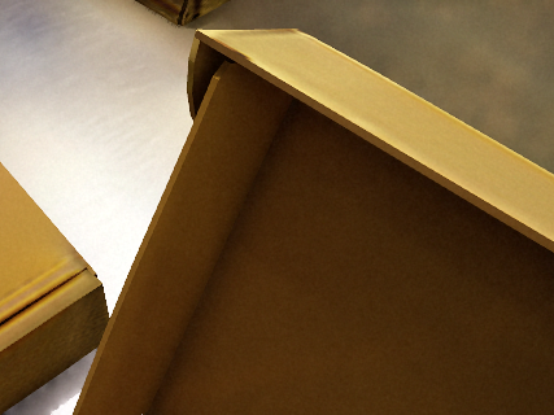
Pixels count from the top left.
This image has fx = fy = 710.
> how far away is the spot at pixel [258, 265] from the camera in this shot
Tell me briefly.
0.187 metres from the camera.
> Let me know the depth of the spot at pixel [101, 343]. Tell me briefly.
It's roughly 0.165 metres from the lens.
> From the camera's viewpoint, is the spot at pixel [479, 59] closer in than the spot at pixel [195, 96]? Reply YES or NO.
NO
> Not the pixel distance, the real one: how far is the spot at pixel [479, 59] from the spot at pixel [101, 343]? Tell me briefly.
They're about 0.295 metres apart.
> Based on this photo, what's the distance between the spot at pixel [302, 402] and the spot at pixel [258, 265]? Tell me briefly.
Best guess: 0.039 metres.
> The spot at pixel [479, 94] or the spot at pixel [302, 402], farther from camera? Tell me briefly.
I'd go with the spot at pixel [479, 94].
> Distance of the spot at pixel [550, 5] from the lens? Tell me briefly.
0.425 metres, roughly.
